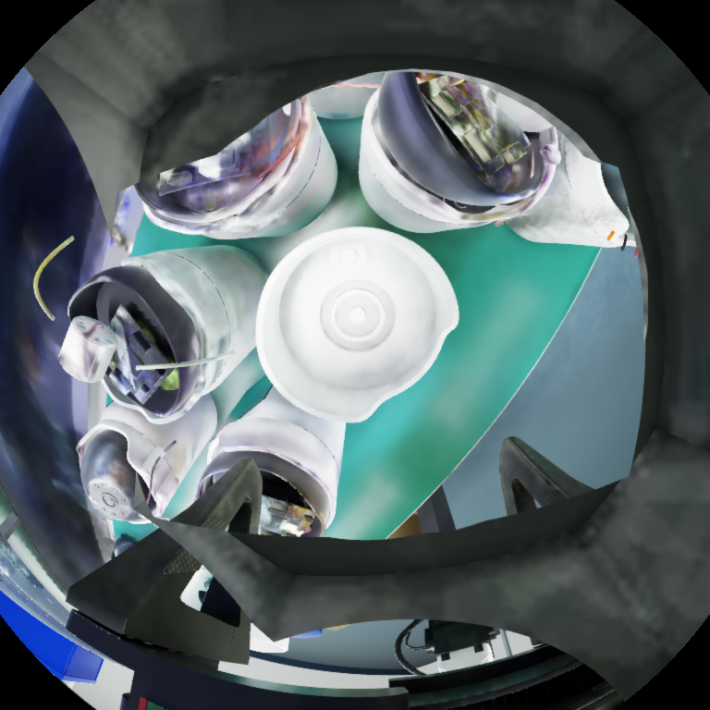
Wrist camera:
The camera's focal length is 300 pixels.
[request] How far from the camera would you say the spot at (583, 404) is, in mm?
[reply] 1143 mm
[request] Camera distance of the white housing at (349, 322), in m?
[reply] 0.157 m
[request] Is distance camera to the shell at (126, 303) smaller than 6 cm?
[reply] no
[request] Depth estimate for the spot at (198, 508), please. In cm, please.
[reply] 7.0 cm
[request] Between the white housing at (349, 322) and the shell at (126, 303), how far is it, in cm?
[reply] 11.2 cm
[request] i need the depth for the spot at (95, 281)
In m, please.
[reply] 0.089 m
